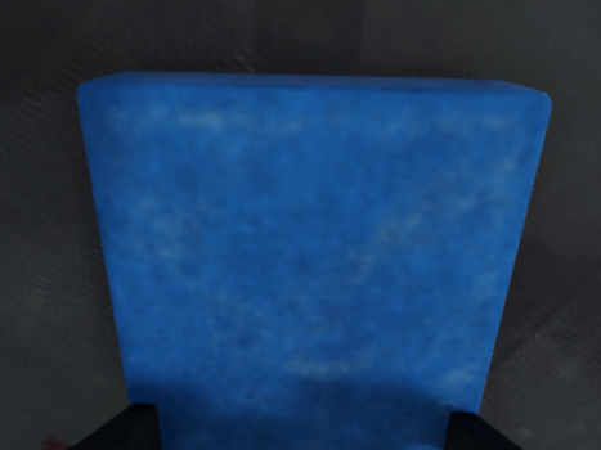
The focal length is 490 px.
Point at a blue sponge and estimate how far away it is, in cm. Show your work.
Pixel: (273, 239)
Edge pixels: (112, 307), (501, 316)
Size in pixels = √((501 - 112)² + (316 - 307)²) = 389 px
Physical size ≈ 7.1 cm
Depth = focal length · physical size / size in pixels = 490 · 7.1 / 389 = 8.9 cm
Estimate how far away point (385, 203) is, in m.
0.080
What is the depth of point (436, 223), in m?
0.081
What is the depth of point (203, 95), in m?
0.073
